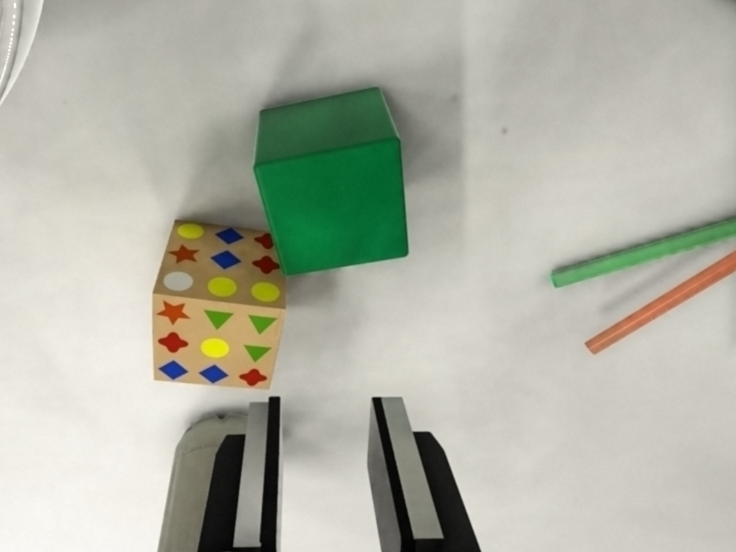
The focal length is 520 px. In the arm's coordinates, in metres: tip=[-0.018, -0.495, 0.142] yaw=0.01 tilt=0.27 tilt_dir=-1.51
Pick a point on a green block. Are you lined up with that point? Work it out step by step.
Green block: at (360, 211)
Where the gripper would land: (314, 218)
Gap right in the image ≈ 0.016 m
Gap up in the image ≈ 0.004 m
Image right, in the arm's axes = (cos(yaw), sin(yaw)) = (cos(0.01), sin(0.01)) = (1.000, 0.010)
Image up, in the arm's axes = (-sin(yaw), cos(yaw)) = (-0.010, 1.000)
Move = gap right × image right + gap up × image up = 0.016 × (1.000, 0.010) + 0.004 × (-0.010, 1.000) = (0.016, 0.004) m
Goal = tip + move = (-0.018, -0.495) + (0.016, 0.004) = (-0.002, -0.491) m
Distance to move = √(0.016² + 0.004²) = 0.016 m
Lined up (within 0.02 m)? 0.016 < 0.02, so yes
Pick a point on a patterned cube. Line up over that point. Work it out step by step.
Patterned cube: at (234, 285)
Where the gripper would land: (314, 218)
Gap right in the image ≈ -0.032 m
Gap up in the image ≈ -0.037 m
Image right, in the arm's axes = (cos(yaw), sin(yaw)) = (cos(0.01), sin(0.01)) = (1.000, 0.010)
Image up, in the arm's axes = (-sin(yaw), cos(yaw)) = (-0.010, 1.000)
Move = gap right × image right + gap up × image up = -0.032 × (1.000, 0.010) + (-0.037) × (-0.010, 1.000) = (-0.032, -0.037) m
Goal = tip + move = (-0.018, -0.495) + (-0.032, -0.037) = (-0.050, -0.532) m
Distance to move = √((-0.032)² + (-0.037)²) = 0.049 m
Already lined up (within 0.02 m)? 0.049 ≥ 0.02, so no
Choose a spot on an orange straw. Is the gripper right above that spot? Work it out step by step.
Orange straw: at (668, 301)
Where the gripper would land: (314, 218)
Gap right in the image ≈ 0.171 m
Gap up in the image ≈ -0.064 m
Image right, in the arm's axes = (cos(yaw), sin(yaw)) = (cos(0.01), sin(0.01)) = (1.000, 0.010)
Image up, in the arm's axes = (-sin(yaw), cos(yaw)) = (-0.010, 1.000)
Move = gap right × image right + gap up × image up = 0.171 × (1.000, 0.010) + (-0.064) × (-0.010, 1.000) = (0.172, -0.062) m
Goal = tip + move = (-0.018, -0.495) + (0.172, -0.062) = (0.154, -0.557) m
Distance to move = √(0.172² + (-0.062)²) = 0.183 m
Lined up (within 0.02 m)? 0.183 ≥ 0.02, so no
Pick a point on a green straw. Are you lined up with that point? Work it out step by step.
Green straw: at (600, 267)
Where the gripper would land: (314, 218)
Gap right in the image ≈ 0.145 m
Gap up in the image ≈ -0.057 m
Image right, in the arm's axes = (cos(yaw), sin(yaw)) = (cos(0.01), sin(0.01)) = (1.000, 0.010)
Image up, in the arm's axes = (-sin(yaw), cos(yaw)) = (-0.010, 1.000)
Move = gap right × image right + gap up × image up = 0.145 × (1.000, 0.010) + (-0.057) × (-0.010, 1.000) = (0.146, -0.056) m
Goal = tip + move = (-0.018, -0.495) + (0.146, -0.056) = (0.128, -0.551) m
Distance to move = √(0.146² + (-0.056)²) = 0.156 m
Lined up (within 0.02 m)? 0.156 ≥ 0.02, so no
